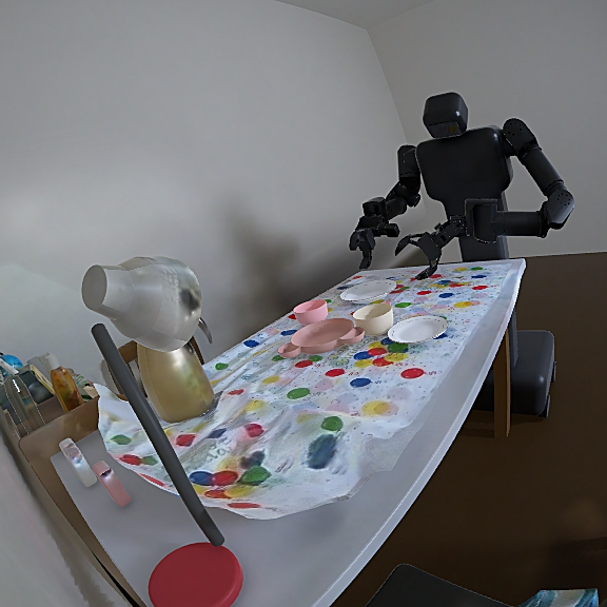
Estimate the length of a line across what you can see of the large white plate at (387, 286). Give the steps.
Real span ≈ 19.2 cm
Edges: (340, 299), (396, 285)
Apparent span = √((396 - 340)² + (299 - 285)²) = 58 px
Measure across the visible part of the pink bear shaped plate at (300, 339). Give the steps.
Real span ≈ 22.0 cm
Edges: (278, 347), (360, 327)
Apparent span = √((360 - 278)² + (347 - 327)²) = 84 px
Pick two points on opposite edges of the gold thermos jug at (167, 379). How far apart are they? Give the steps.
Real span ≈ 13.7 cm
Edges: (145, 389), (202, 365)
Apparent span = √((202 - 145)² + (389 - 365)²) = 62 px
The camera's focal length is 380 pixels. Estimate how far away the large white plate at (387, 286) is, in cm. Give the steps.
Distance from the camera = focal length × real span / apparent span = 380 × 19.2 / 58 = 125.8 cm
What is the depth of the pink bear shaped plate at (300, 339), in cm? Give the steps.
Distance from the camera = focal length × real span / apparent span = 380 × 22.0 / 84 = 99.5 cm
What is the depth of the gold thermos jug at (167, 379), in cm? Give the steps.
Distance from the camera = focal length × real span / apparent span = 380 × 13.7 / 62 = 84.0 cm
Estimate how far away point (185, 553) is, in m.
0.410
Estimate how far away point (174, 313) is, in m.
0.471
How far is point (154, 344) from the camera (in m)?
0.491
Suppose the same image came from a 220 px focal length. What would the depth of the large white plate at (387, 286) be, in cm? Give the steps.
Distance from the camera = focal length × real span / apparent span = 220 × 19.2 / 58 = 72.8 cm
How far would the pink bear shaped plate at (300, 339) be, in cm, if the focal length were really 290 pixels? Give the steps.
Distance from the camera = focal length × real span / apparent span = 290 × 22.0 / 84 = 76.0 cm
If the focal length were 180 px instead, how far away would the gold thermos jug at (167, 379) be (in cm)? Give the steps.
Distance from the camera = focal length × real span / apparent span = 180 × 13.7 / 62 = 39.8 cm
